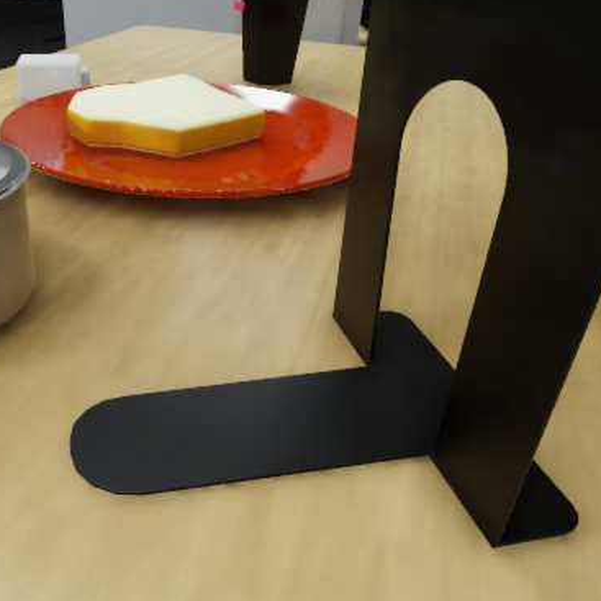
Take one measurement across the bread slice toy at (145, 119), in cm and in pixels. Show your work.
True span ≈ 13.3 cm
Endpoints: (69, 131), (254, 104)
Span in the image = √((254 - 69)² + (131 - 104)²) = 187 px
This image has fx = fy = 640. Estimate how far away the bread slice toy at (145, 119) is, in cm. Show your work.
Depth = focal length × true span / span in the image = 640 × 13.3 / 187 = 45.5 cm
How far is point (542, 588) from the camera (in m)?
0.17
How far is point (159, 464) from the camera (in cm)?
19.7
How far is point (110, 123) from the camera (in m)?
0.42
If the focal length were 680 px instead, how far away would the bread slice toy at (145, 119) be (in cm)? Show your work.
Depth = focal length × true span / span in the image = 680 × 13.3 / 187 = 48.4 cm
